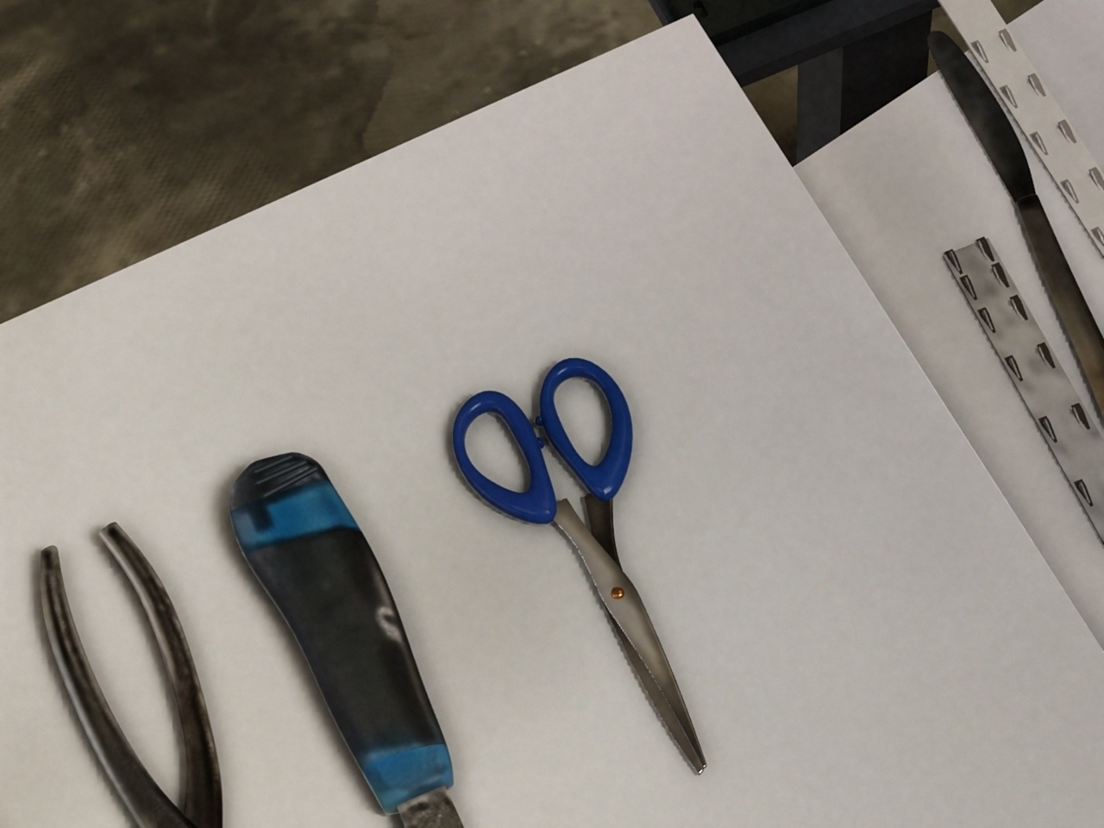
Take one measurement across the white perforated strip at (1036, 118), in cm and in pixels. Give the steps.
Physical size ≈ 1.9 cm
Opposite edges: (1020, 129), (1058, 105)
Apparent size = √((1058 − 1020)² + (129 − 105)²) = 45 px
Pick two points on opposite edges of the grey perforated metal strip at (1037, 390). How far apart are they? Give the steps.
Physical size ≈ 2.0 cm
Opposite edges: (1022, 399), (1065, 374)
Apparent size = √((1065 − 1022)² + (399 − 374)²) = 50 px
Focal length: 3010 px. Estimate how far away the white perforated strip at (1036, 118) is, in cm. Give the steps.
Distance from the camera = focal length × physical size ÷ apparent size = 3010 × 1.9 ÷ 45 = 127.1 cm
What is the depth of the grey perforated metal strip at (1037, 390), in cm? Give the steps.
Distance from the camera = focal length × physical size ÷ apparent size = 3010 × 2.0 ÷ 50 = 120.4 cm
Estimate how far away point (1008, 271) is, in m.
1.167
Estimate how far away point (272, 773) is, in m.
1.069
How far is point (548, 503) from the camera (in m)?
1.102
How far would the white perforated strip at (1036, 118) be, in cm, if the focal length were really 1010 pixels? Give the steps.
Distance from the camera = focal length × physical size ÷ apparent size = 1010 × 1.9 ÷ 45 = 42.6 cm
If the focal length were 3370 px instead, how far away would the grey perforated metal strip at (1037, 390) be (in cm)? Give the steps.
Distance from the camera = focal length × physical size ÷ apparent size = 3370 × 2.0 ÷ 50 = 134.8 cm
